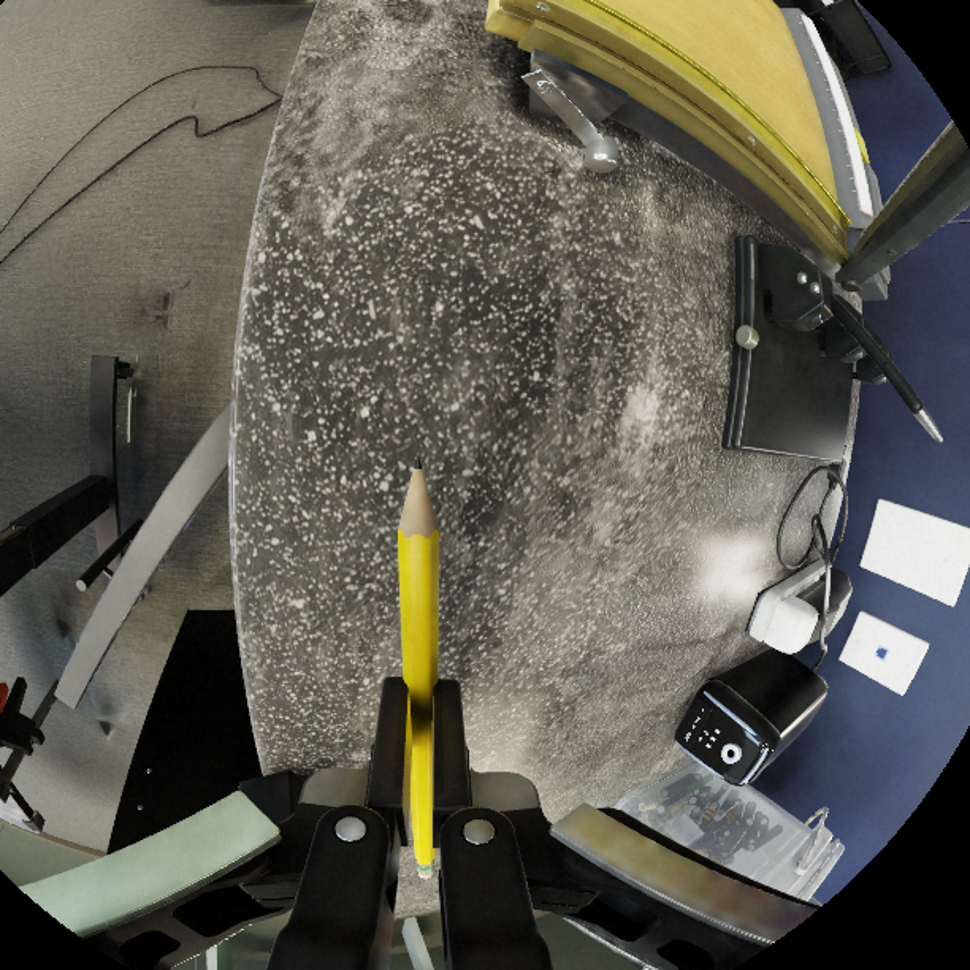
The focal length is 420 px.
Operator: how far to the white gray electrical appliance at (780, 611) from the fingertips
Robot: 36.2 centimeters.
Operator: how far to the black electric pencil sharpener at (742, 709) from the fingertips
Robot: 34.7 centimeters.
Operator: how far to the yellow paper cutter at (598, 15) from the fingertips
Robot: 26.6 centimeters.
